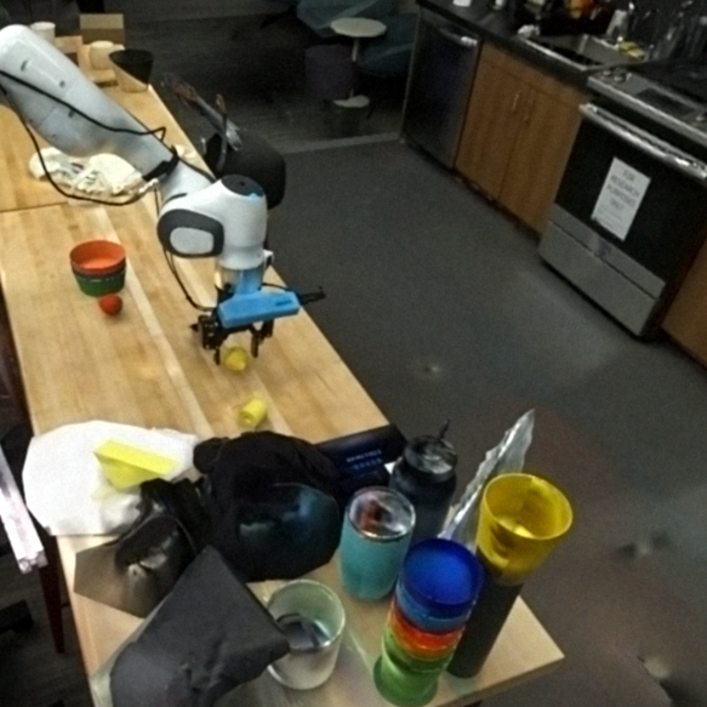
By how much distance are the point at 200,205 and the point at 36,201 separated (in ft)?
3.038

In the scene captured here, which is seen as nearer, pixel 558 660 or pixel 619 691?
pixel 558 660

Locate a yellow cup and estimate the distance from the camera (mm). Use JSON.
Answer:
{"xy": [532, 518], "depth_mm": 777}

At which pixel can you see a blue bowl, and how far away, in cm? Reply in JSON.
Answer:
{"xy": [448, 589], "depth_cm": 79.7}

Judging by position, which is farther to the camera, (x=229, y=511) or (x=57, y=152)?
(x=57, y=152)

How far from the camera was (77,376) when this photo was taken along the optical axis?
1.268 metres

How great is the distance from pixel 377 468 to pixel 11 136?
1.721 metres

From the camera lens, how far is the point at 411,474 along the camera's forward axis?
3.002ft

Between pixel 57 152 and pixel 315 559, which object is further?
pixel 57 152

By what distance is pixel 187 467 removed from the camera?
1.071 metres

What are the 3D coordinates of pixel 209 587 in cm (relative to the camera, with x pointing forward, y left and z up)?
(77.3, 16.8, -27.2)

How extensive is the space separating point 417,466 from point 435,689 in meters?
0.285

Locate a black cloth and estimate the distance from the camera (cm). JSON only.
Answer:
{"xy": [262, 473], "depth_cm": 101.8}

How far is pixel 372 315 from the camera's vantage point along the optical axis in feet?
10.797

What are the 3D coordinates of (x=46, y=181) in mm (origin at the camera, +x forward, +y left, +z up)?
(1896, 851, 472)

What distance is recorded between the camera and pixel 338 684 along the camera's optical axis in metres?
0.856

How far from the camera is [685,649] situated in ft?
6.925

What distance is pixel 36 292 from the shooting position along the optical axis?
4.826 ft

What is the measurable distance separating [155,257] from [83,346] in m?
0.366

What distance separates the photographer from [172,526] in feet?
3.019
